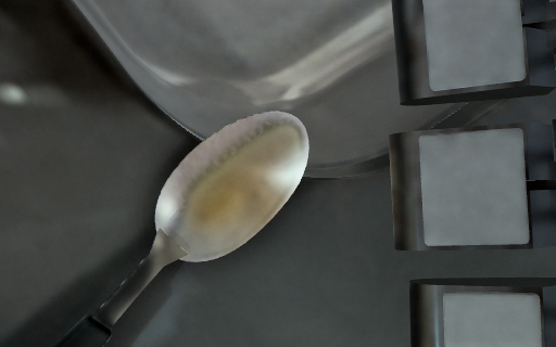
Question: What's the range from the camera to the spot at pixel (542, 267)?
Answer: 272 millimeters

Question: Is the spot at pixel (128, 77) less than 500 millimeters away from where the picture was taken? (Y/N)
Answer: Y

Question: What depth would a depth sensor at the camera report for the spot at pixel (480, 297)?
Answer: 138 millimeters

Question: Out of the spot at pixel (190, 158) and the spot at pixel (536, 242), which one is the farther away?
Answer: the spot at pixel (190, 158)

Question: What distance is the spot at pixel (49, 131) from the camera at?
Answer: 198 millimeters

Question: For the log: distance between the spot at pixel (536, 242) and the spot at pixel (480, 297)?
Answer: 19 millimeters

